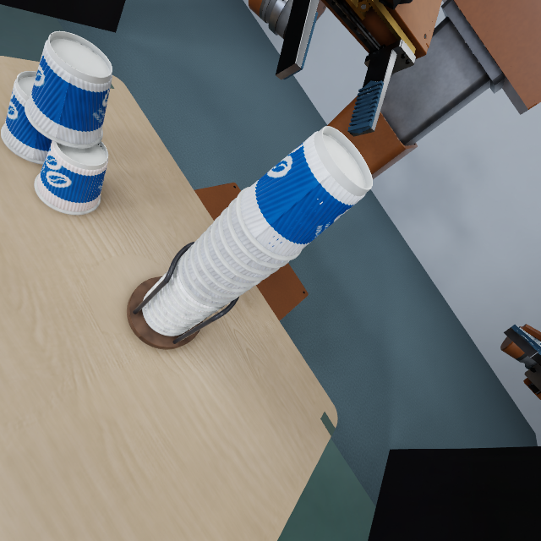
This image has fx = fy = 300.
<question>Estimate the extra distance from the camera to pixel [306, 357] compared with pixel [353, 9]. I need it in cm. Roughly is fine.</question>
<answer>119 cm</answer>
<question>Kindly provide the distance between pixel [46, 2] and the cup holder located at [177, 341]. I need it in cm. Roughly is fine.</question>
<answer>174 cm</answer>
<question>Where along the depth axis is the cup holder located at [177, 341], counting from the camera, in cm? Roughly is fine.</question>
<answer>41 cm</answer>
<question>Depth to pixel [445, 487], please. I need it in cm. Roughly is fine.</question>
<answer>120 cm</answer>
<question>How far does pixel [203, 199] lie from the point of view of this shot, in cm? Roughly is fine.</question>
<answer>108 cm</answer>
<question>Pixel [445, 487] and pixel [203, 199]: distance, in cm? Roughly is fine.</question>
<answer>148 cm</answer>
